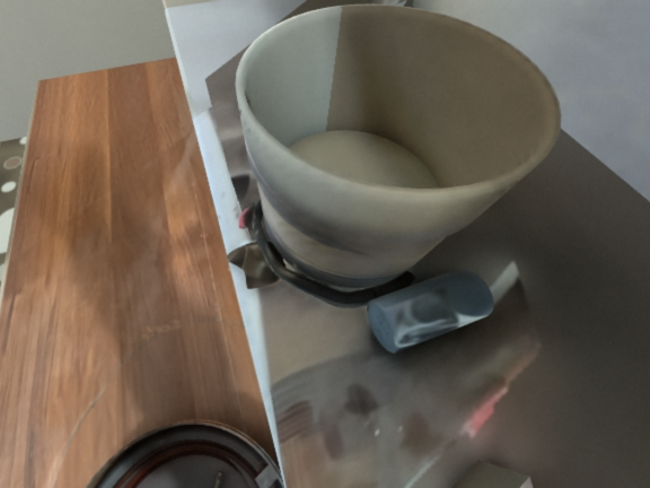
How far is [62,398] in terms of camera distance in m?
0.324

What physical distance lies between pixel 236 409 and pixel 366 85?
40.2 cm

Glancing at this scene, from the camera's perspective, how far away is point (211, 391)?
1.186ft

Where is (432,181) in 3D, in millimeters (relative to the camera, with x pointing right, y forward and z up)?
(83, 240, 51)

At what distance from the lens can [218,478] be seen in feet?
0.932

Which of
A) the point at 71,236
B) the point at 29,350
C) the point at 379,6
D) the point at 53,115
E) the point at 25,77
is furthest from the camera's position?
the point at 25,77

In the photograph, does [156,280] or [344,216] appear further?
[156,280]

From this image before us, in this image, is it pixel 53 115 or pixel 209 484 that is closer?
pixel 209 484

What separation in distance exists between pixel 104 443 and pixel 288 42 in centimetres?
48.3

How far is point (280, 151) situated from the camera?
0.113 meters

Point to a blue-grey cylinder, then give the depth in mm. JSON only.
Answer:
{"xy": [438, 315], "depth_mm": 182}

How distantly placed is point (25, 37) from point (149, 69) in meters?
0.758

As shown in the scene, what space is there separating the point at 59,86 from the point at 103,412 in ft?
2.638

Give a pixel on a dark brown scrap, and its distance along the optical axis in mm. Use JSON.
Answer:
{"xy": [252, 263], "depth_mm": 204}

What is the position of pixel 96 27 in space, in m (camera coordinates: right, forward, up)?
(-0.911, 0.960, 0.860)

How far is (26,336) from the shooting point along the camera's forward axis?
34.9cm

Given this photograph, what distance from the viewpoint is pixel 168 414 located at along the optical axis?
1.116ft

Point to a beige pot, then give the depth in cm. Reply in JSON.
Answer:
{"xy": [326, 154], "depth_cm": 24.2}

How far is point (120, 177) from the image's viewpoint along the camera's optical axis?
1.662 feet

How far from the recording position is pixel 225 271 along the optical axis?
1.465 feet
